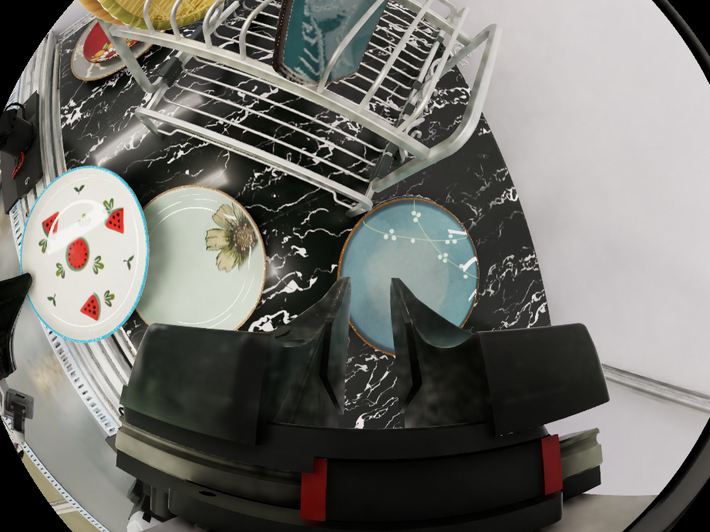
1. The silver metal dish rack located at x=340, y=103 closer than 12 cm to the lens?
no
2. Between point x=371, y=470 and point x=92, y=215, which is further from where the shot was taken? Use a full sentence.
Out of point x=92, y=215 and point x=371, y=470, the one further from the camera is point x=92, y=215.
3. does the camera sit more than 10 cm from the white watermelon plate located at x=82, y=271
yes
